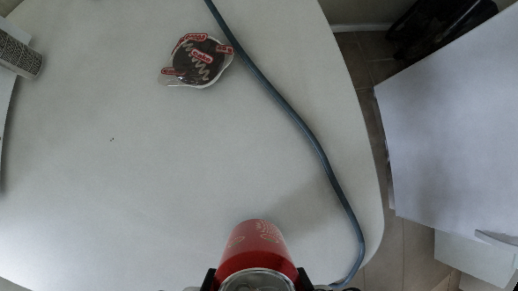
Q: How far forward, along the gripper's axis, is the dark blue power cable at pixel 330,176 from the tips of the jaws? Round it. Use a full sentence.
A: Along where the gripper points, the separation between its tips and the dark blue power cable at pixel 330,176 is 0.08 m.
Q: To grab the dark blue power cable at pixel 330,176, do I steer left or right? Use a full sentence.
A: Compared with the jaws, the dark blue power cable at pixel 330,176 is off to the right.
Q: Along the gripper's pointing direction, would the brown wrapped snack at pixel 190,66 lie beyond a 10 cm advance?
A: No.
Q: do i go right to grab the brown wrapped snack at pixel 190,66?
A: No.
